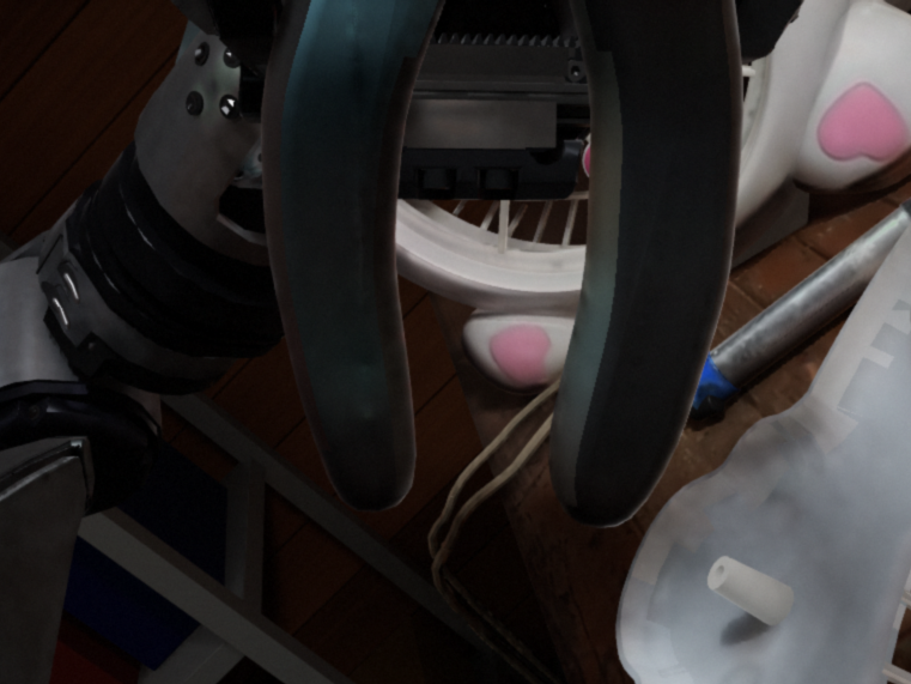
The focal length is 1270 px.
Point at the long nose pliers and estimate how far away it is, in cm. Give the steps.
Position in the image: (635, 339)
Endpoints: (585, 260), (730, 267)
Apparent size = sqrt((730 - 585)^2 + (267 - 260)^2) = 145 px
Real size: about 1.7 cm
Distance from the camera = focal length * real size / apparent size = 1270 * 1.7 / 145 = 14.9 cm
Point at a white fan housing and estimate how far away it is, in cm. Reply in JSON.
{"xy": [801, 533], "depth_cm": 26.3}
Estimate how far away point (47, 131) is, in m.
1.415
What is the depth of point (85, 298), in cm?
35.9
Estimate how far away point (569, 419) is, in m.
0.158
